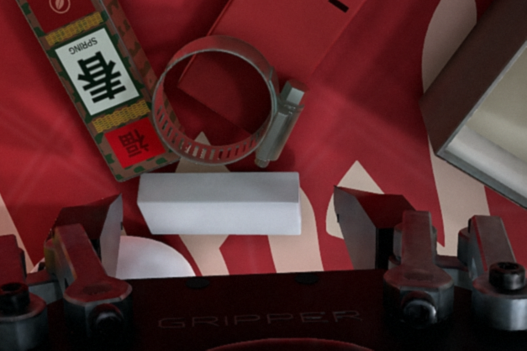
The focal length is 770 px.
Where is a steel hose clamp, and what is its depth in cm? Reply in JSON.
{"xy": [266, 140], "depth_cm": 21.6}
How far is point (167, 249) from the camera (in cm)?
25.7
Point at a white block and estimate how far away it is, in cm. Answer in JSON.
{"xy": [277, 193], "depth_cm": 23.3}
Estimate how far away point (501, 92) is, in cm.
22.6
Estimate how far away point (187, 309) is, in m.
0.130
